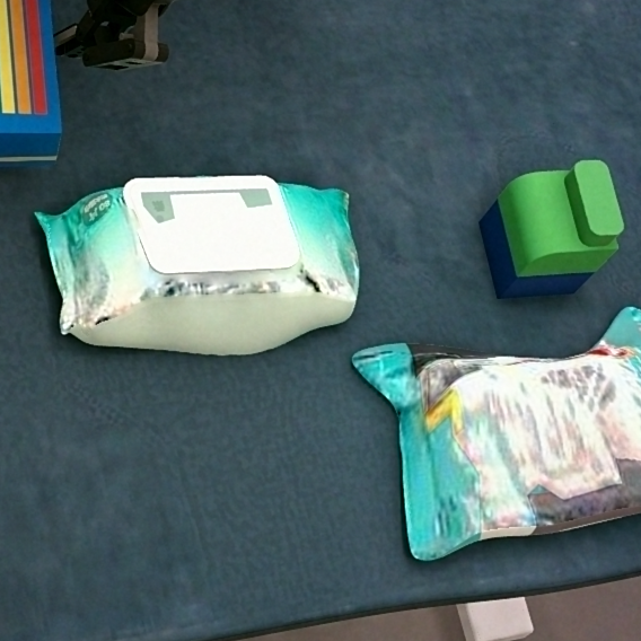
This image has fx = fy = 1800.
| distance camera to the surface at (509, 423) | 1.17 meters. |
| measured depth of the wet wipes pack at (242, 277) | 1.16 meters. |
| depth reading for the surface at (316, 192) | 1.22 meters. |
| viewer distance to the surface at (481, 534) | 1.15 meters. |
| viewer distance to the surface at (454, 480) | 1.16 meters. |
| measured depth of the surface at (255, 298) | 1.16 meters. |
